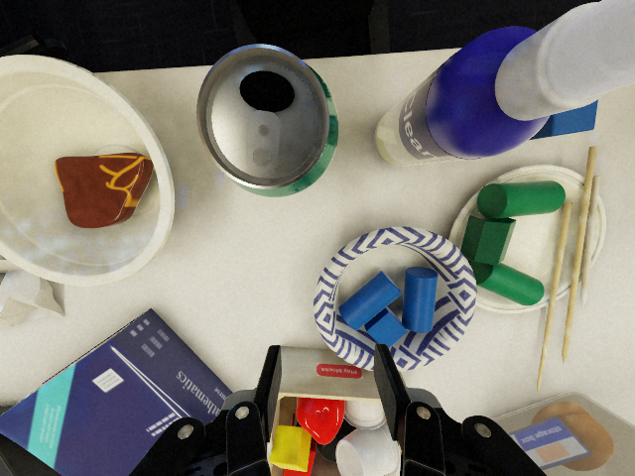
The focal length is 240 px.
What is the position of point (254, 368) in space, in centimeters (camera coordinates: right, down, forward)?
(-7.4, 15.3, 27.9)

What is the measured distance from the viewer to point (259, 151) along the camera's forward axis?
105 millimetres

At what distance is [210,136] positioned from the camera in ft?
0.343

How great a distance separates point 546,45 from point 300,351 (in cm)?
27.8

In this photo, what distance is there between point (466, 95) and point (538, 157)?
7.69 inches

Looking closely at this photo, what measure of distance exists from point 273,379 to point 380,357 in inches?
2.13

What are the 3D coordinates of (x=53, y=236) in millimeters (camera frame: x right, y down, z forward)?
(-224, -1, 203)

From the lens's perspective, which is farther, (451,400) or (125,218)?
(451,400)

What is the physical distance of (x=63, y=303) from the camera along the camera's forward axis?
258 mm

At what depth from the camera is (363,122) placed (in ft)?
0.693

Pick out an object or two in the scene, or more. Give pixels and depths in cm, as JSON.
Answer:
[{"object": "yellow block", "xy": [297, 455], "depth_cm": 22.1}, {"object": "toy steak", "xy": [102, 185], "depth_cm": 20.1}, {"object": "blue spray bottle", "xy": [513, 85], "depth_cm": 7.5}, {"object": "wooden skewer", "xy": [586, 181], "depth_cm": 20.7}, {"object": "green soda can", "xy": [241, 129], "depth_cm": 10.3}]

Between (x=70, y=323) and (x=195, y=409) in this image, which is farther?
(x=70, y=323)

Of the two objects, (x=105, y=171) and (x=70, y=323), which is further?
(x=70, y=323)

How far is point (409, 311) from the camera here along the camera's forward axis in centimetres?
23.1

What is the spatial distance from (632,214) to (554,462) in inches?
9.94

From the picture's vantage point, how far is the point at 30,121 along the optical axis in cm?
18.3

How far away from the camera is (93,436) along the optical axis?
0.242m

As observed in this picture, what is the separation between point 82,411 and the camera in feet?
0.768
